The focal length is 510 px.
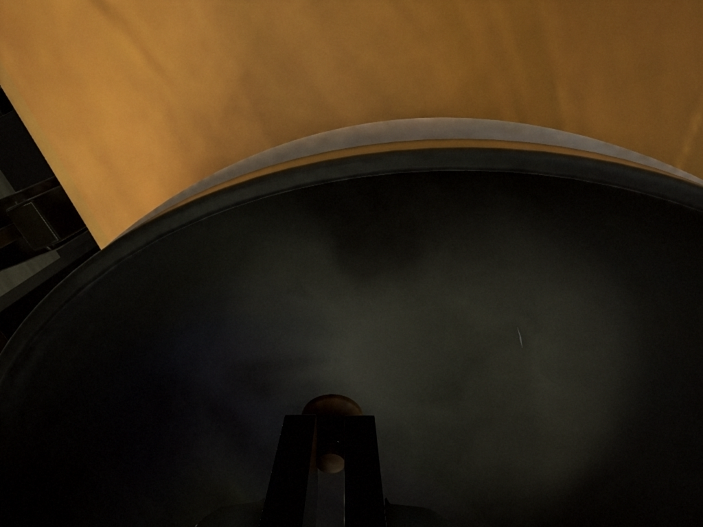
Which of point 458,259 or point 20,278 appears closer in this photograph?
point 458,259

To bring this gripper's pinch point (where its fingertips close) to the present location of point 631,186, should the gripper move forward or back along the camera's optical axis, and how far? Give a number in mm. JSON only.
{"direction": "back", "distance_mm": 59}

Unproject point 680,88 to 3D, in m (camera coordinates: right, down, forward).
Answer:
(0.080, -0.043, 0.124)

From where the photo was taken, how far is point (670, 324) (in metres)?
0.133

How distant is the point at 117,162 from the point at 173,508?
10.6cm

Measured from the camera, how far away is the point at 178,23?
135 millimetres

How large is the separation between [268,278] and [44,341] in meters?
0.072

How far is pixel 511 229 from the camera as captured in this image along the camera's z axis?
0.137 m

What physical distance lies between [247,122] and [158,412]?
88mm

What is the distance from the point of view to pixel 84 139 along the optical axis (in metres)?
0.153

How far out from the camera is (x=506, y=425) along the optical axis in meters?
0.172

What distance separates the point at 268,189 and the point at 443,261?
0.313 feet

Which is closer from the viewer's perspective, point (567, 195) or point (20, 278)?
point (567, 195)

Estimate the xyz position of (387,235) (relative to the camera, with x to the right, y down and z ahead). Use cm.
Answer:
(1.0, -0.8, 14.3)

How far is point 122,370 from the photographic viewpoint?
0.132m

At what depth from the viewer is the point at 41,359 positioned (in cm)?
9.0

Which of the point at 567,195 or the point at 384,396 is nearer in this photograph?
the point at 567,195

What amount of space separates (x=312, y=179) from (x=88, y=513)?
0.116 metres

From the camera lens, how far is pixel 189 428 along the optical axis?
16.0 cm

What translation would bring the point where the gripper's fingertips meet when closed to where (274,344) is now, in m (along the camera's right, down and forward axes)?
(-0.020, -0.018, 0.045)

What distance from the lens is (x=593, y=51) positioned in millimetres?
123

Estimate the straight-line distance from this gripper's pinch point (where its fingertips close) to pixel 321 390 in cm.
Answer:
5.7

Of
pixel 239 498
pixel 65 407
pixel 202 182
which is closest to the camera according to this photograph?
pixel 202 182

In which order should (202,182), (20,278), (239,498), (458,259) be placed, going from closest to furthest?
(202,182)
(458,259)
(239,498)
(20,278)

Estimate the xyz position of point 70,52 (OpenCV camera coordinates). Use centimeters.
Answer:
(-7.9, -5.9, 14.2)

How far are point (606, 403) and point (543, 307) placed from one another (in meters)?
0.037

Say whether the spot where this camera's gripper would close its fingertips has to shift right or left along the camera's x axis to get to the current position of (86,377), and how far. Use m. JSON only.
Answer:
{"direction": "left", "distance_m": 0.057}
